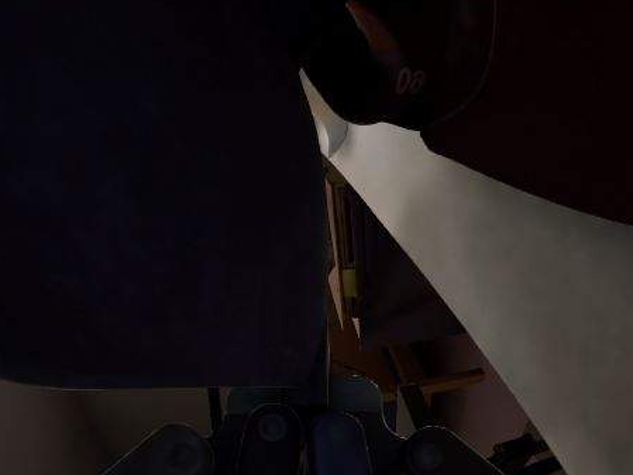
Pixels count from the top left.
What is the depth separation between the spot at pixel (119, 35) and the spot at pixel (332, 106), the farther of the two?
5.6 inches
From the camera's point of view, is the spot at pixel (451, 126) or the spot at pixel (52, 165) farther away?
the spot at pixel (451, 126)
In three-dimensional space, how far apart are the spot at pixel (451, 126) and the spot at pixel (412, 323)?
40.9 inches
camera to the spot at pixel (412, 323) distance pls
42.1 inches
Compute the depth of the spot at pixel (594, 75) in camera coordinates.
1.7 inches
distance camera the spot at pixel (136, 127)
2.2 inches
